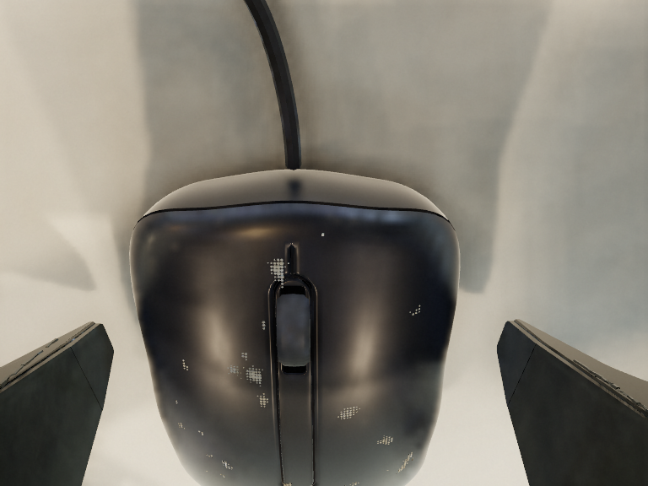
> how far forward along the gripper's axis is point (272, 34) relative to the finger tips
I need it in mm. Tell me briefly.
About 7 mm along the axis.
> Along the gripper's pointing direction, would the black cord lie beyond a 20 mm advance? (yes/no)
No.
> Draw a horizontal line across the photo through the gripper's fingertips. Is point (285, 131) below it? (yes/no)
No.
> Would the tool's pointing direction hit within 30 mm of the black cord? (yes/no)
No.
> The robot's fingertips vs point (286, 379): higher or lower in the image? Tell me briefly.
In the image, the robot's fingertips appear higher than point (286, 379).
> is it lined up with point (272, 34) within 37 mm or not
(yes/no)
No.
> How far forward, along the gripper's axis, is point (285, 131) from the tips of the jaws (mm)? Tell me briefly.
7 mm more.
